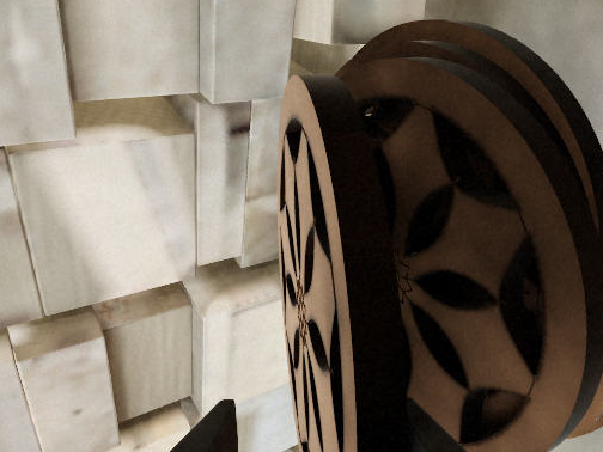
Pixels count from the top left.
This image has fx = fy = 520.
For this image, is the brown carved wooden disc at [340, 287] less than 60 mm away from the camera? no
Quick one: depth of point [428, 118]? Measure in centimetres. approximately 14.3 cm
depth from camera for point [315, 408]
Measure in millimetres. approximately 145 mm
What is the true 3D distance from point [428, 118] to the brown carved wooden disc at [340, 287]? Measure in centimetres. approximately 6.8 cm
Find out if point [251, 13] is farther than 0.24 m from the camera no
